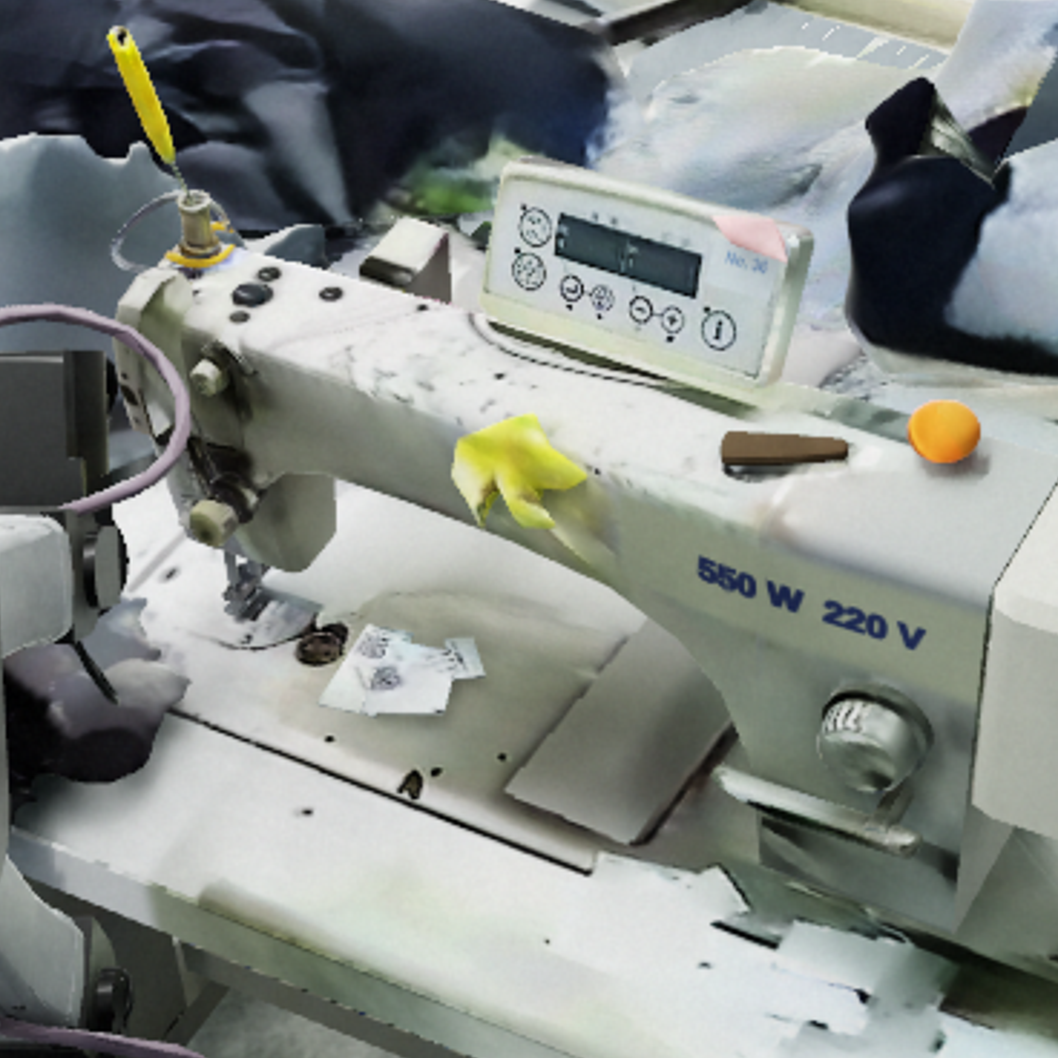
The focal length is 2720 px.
(1) I'd like to know the width of the cream machine control panel.
Solution: 0.08 m
(2) Depth to the cream machine control panel, please.
Solution: 1.31 m
